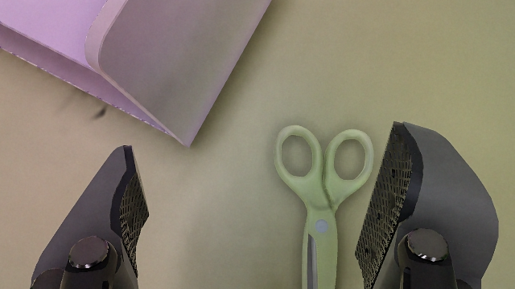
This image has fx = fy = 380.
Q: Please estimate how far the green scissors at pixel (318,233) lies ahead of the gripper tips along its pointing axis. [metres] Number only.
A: 0.036
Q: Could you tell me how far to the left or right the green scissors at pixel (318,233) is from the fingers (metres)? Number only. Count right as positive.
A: +0.036
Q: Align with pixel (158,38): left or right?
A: left
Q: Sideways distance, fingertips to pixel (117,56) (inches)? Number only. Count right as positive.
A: -1.7
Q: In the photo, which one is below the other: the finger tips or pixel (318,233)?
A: pixel (318,233)
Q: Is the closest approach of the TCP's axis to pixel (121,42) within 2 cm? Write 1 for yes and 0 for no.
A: 0
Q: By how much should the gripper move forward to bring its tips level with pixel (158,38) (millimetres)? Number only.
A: 28
